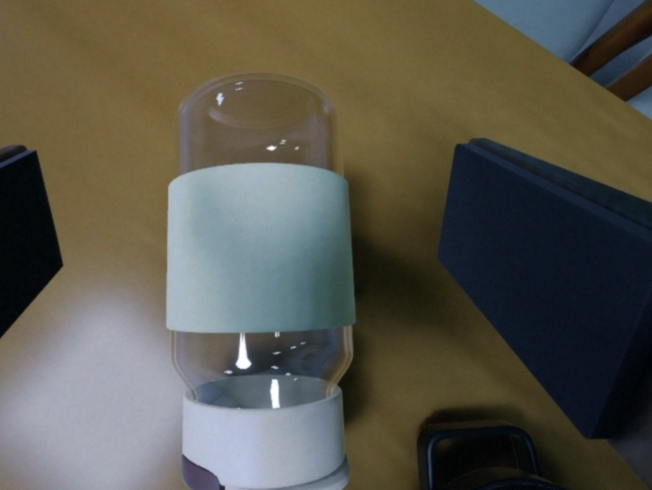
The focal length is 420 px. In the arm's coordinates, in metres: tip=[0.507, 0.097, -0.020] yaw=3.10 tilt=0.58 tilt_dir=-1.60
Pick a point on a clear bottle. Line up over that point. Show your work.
Clear bottle: pixel (240, 247)
Spot straight below the gripper: (256, 237)
Offset right in the picture: about -0.005 m
Offset up in the picture: about -0.004 m
Picture right, in the arm's axes = (cos(yaw), sin(yaw)) = (cos(3.10), sin(3.10)) = (-0.999, 0.042)
Picture up, in the arm's axes = (-sin(yaw), cos(yaw)) = (-0.042, -0.999)
Move = offset right * picture right + offset up * picture up = -0.005 * (-0.999, 0.042) + (-0.004) * (-0.042, -0.999) = (0.005, 0.004) m
New position = tip + move = (0.507, 0.097) + (0.005, 0.004) = (0.512, 0.101) m
Length of the move = sqrt(0.005^2 + 0.004^2) = 0.006 m
Lined up before moving (within 0.02 m)? 0.006 < 0.02, so yes
